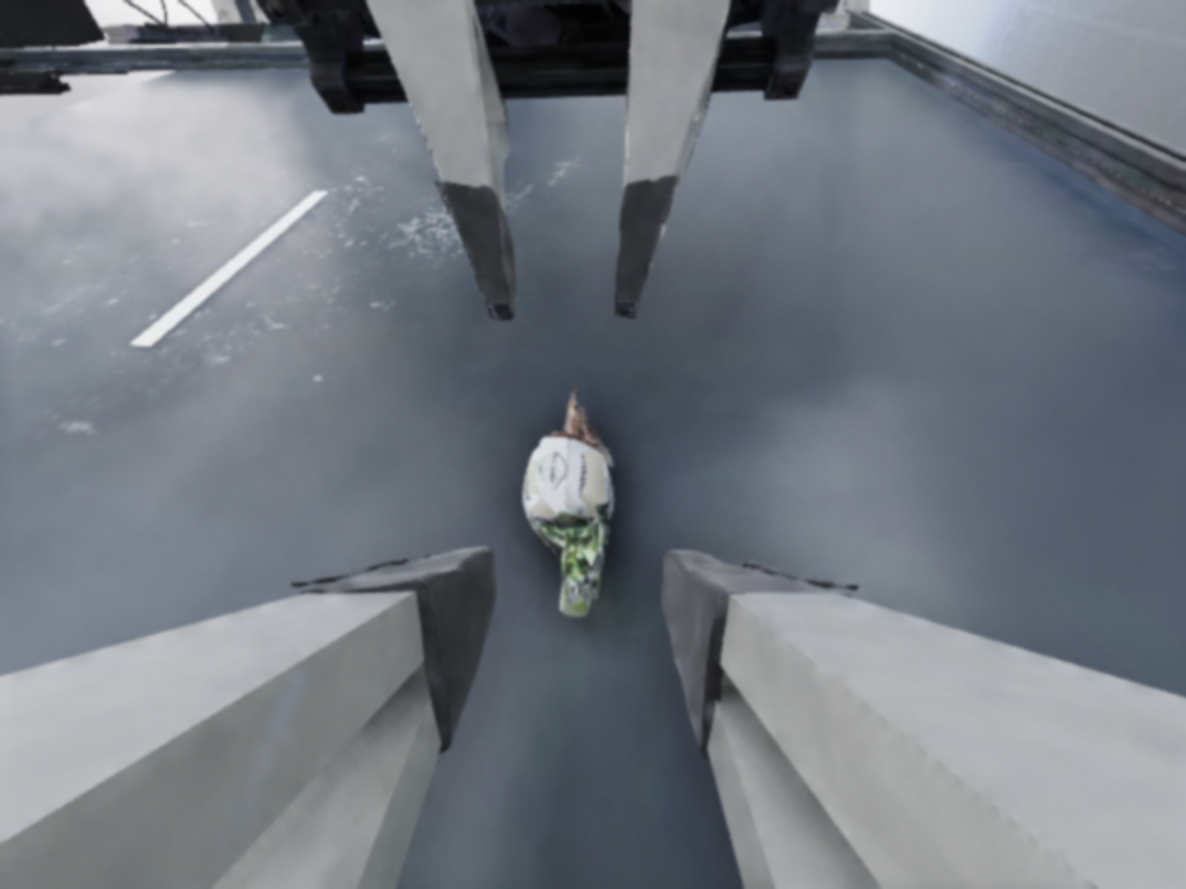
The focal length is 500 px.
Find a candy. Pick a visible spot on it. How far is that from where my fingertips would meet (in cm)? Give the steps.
Where the fingertips would meet: pixel (578, 626), depth ≈ 7.5 cm
Candy: pixel (582, 575), depth ≈ 10.0 cm
Ahead = object depth - fingertip depth = 10.0 - 7.5 = 2.5 cm
Right of the fingertips ≈ 0.0 cm
Down from the fingertips ≈ -0.1 cm
Distance = √(ahead² + right² + down²) = √(2.5² + 0.0² + (-0.1)²) = 2.5 cm
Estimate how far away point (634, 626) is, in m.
0.105
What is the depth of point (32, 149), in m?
0.357
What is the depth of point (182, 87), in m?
0.485
